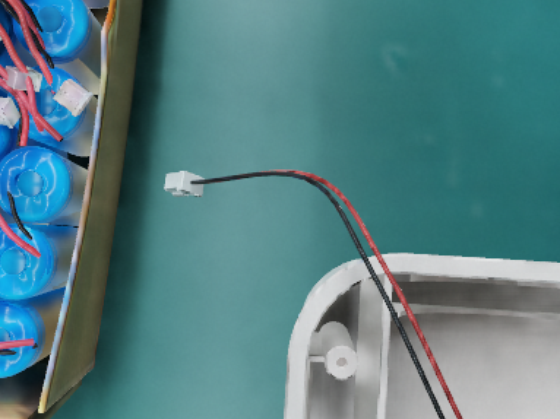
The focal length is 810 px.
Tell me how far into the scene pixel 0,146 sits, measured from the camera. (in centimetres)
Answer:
18.8cm
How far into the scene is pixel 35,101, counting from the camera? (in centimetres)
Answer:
18.4cm
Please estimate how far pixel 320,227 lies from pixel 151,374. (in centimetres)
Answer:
7.1cm
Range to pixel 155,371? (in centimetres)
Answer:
25.4cm
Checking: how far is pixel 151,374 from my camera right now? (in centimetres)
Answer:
25.4cm
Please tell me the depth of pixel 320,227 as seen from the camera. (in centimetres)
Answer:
25.6cm
